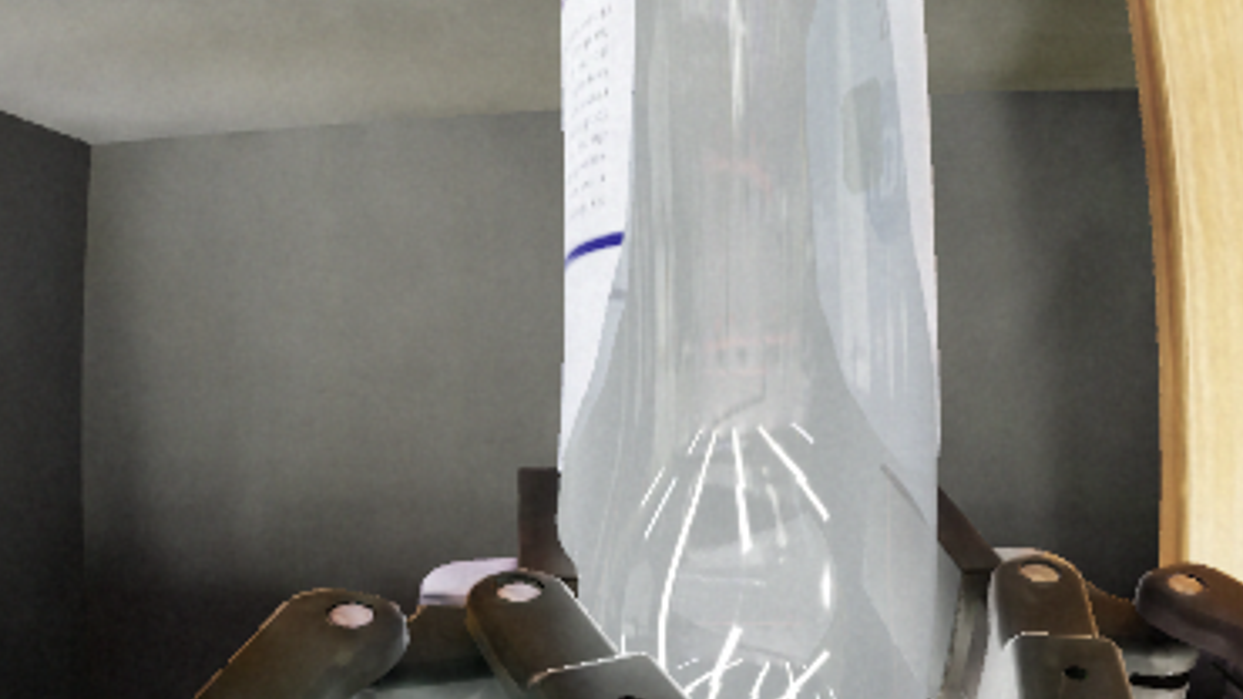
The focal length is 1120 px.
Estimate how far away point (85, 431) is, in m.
0.564
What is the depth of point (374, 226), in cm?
54.5
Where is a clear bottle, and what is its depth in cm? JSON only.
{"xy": [767, 404], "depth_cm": 11.3}
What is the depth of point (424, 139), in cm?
54.6
